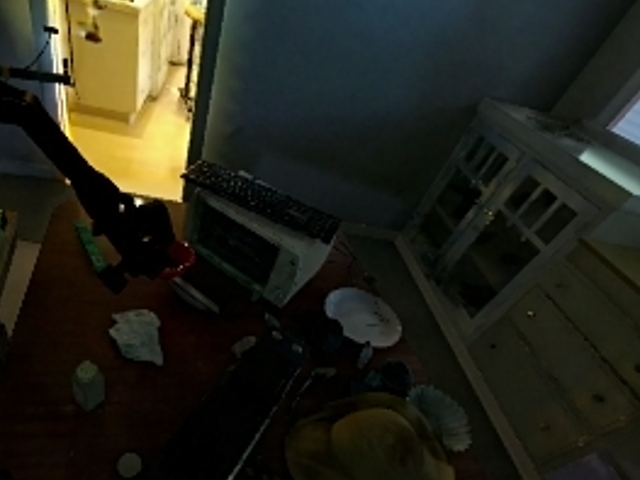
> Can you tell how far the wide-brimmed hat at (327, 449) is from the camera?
674 millimetres
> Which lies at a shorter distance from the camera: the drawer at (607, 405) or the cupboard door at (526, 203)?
the drawer
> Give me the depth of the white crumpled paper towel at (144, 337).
748 millimetres
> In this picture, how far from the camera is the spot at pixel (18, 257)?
1615 millimetres
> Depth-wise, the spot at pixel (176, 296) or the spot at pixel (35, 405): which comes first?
the spot at pixel (35, 405)
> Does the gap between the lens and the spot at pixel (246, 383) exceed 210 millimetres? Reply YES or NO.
YES
